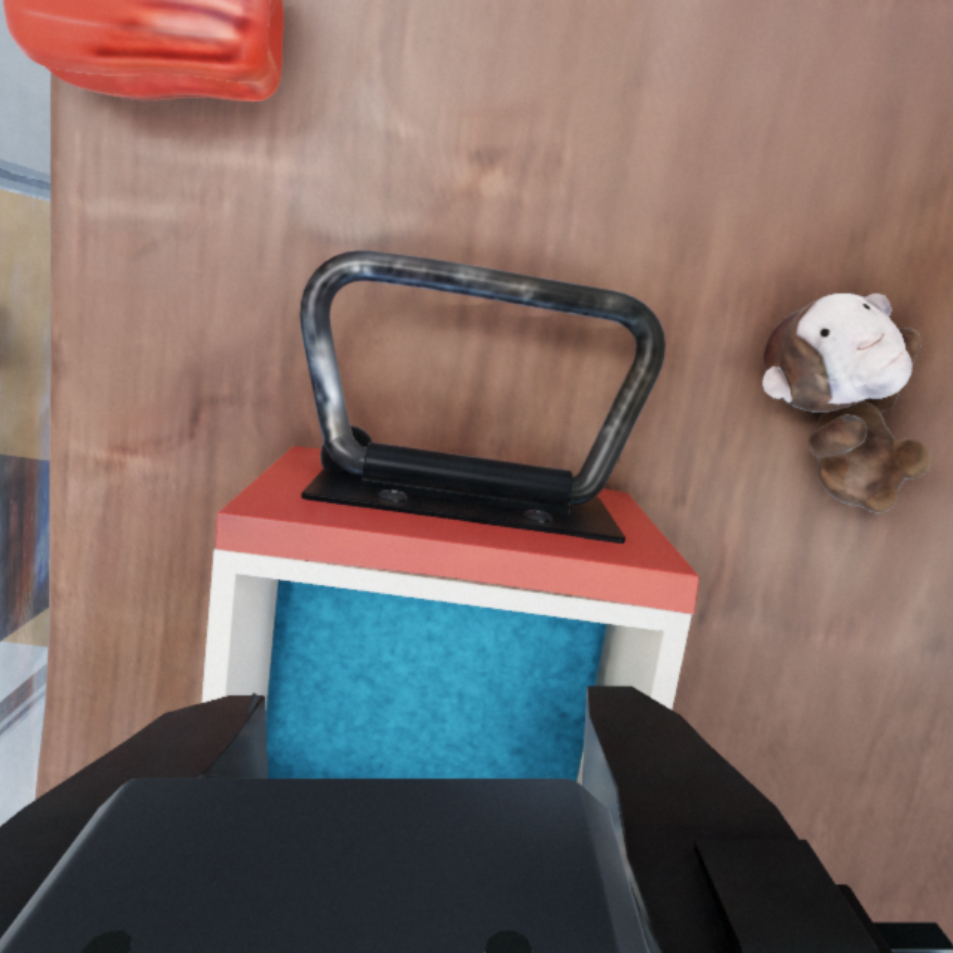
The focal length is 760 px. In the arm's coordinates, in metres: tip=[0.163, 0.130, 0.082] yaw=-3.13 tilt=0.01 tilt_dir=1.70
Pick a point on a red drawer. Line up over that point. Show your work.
Red drawer: at (442, 533)
Where the gripper would land: (445, 566)
Offset right in the picture: about 0.000 m
Offset up in the picture: about 0.009 m
Picture right, in the arm's axes = (cos(yaw), sin(yaw)) = (cos(-3.13), sin(-3.13)) = (-1.000, -0.012)
Picture up, in the arm's axes = (-sin(yaw), cos(yaw)) = (0.012, -1.000)
Move = offset right * picture right + offset up * picture up = 0.000 * (-1.000, -0.012) + 0.009 * (0.012, -1.000) = (0.000, -0.009) m
Target = tip + move = (0.163, 0.130) + (0.000, -0.009) = (0.163, 0.121) m
Length of the move = sqrt(0.000^2 + (-0.009)^2) = 0.009 m
Lined up before the move (within 0.02 m)? 0.009 < 0.02, so yes
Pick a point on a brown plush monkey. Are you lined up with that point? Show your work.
Brown plush monkey: at (810, 365)
Where the gripper would land: (445, 566)
Offset right in the picture: about 0.108 m
Offset up in the picture: about 0.046 m
Picture right, in the arm's axes = (cos(yaw), sin(yaw)) = (cos(-3.13), sin(-3.13)) = (-1.000, -0.012)
Picture up, in the arm's axes = (-sin(yaw), cos(yaw)) = (0.012, -1.000)
Move = offset right * picture right + offset up * picture up = 0.108 * (-1.000, -0.012) + 0.046 * (0.012, -1.000) = (-0.107, -0.047) m
Target = tip + move = (0.163, 0.130) + (-0.107, -0.047) = (0.056, 0.083) m
Length of the move = sqrt((-0.107)^2 + (-0.047)^2) = 0.117 m
Lined up (within 0.02 m)? 0.117 >= 0.02, so no
